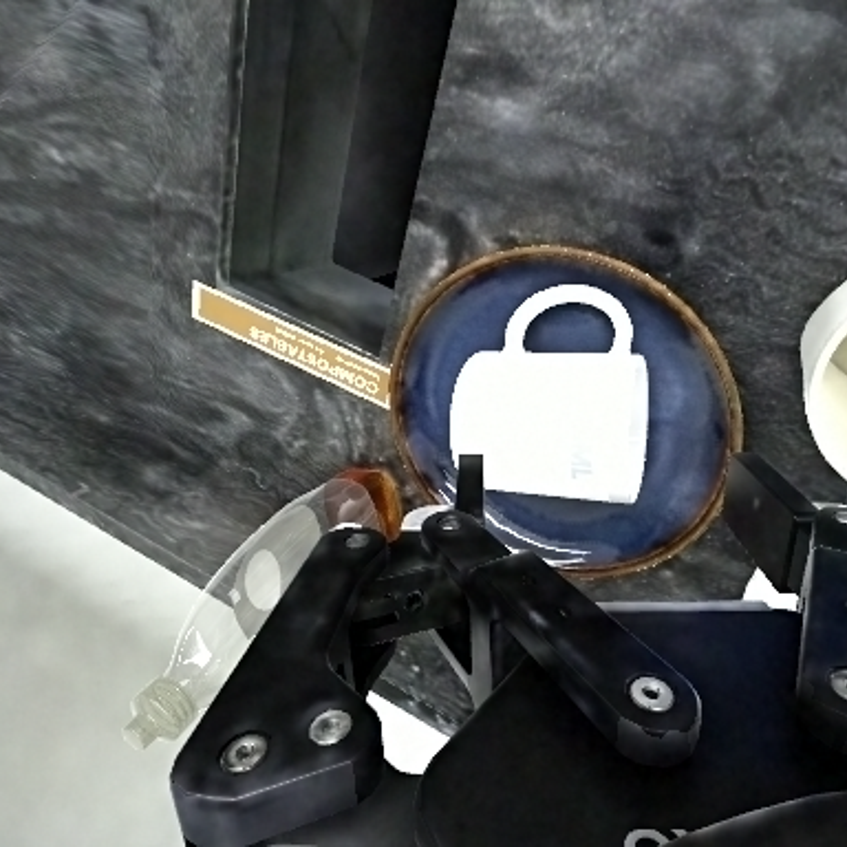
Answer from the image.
(1) For a 89 millimeters opening, is the white mug seen at (579, 422) narrow enough?
[A] No [B] Yes
Solution: [A] No
